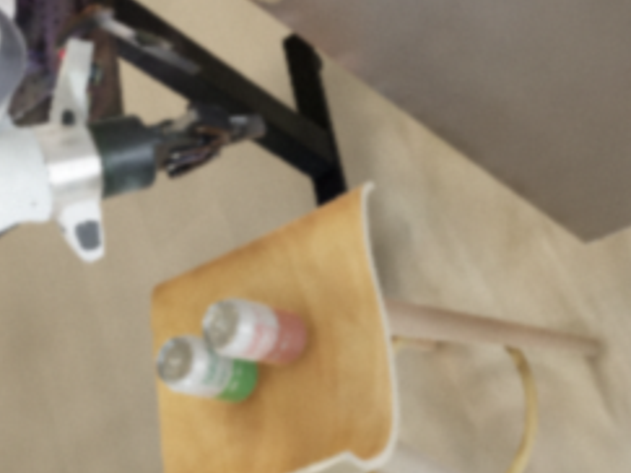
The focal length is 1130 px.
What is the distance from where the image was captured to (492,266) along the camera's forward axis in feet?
6.344

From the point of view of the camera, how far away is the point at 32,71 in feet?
5.295

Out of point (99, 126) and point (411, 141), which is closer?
point (99, 126)

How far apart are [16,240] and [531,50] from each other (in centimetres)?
178.2

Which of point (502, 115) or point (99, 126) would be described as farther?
point (502, 115)

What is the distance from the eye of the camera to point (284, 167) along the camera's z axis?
230.7 cm

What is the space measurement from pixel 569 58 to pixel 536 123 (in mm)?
130

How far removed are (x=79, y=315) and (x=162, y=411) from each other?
1122mm

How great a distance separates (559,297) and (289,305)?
0.620 metres

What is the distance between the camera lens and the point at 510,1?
1.193m

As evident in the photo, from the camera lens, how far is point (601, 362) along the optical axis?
69.24 inches

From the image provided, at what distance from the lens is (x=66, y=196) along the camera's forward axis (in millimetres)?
1029

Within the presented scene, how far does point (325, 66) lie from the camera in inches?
91.60

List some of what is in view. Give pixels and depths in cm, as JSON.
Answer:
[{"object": "drink can", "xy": [224, 331], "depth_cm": 128.8}, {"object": "wooden stool", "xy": [250, 450], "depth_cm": 136.8}, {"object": "soda can", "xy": [190, 357], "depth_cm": 131.0}]

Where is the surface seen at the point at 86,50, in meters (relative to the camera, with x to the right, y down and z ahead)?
(-0.210, -0.172, 1.052)

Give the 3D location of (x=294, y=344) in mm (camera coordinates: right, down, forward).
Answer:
(-23, 125, 1340)

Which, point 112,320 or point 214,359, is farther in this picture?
point 112,320

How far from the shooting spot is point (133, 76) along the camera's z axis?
2699 mm
